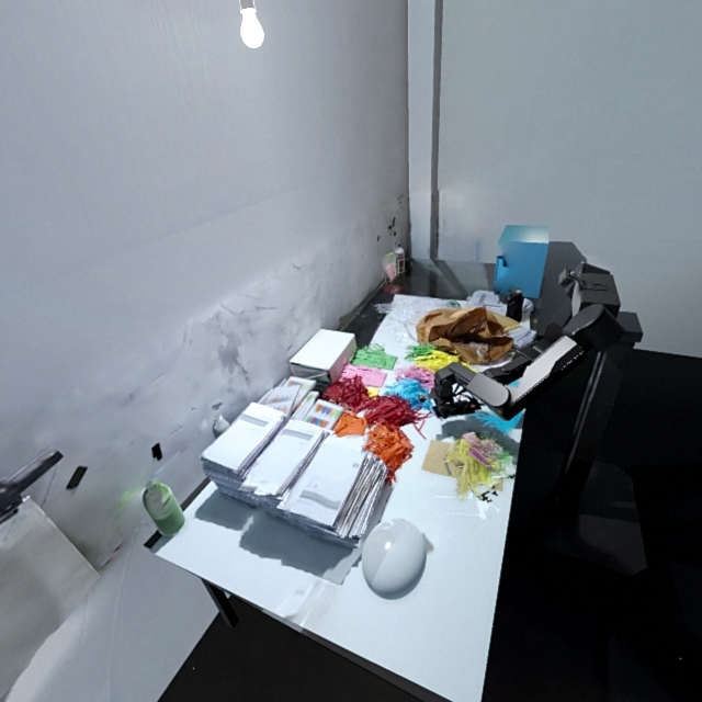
Input: which is nearer, the smooth white dome located at (402, 572) or the white box located at (319, 359)
Output: The smooth white dome.
Input: I want the one farther from the camera, pixel (370, 573) or pixel (319, 347).
Output: Pixel (319, 347).
Input: I want the one farther from the camera, pixel (317, 352) or pixel (555, 329).
Output: Pixel (317, 352).
Input: Give the depth of pixel (559, 307) relative to the camera. [centimeters]
Output: 158cm.
